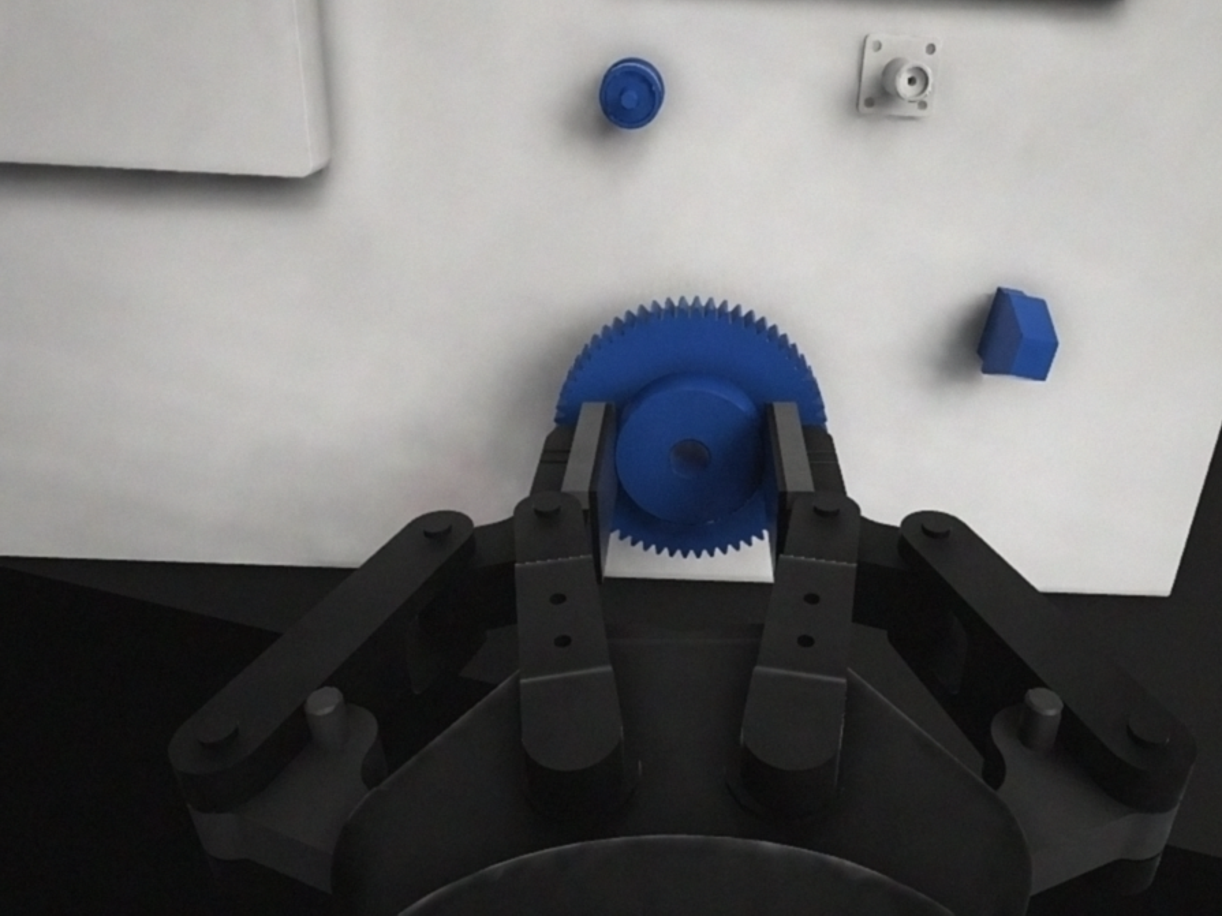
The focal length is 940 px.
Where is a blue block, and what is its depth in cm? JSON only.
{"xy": [1020, 322], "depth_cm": 22.0}
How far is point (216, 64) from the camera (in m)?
0.20
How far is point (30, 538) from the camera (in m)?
0.26
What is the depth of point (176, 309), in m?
0.24
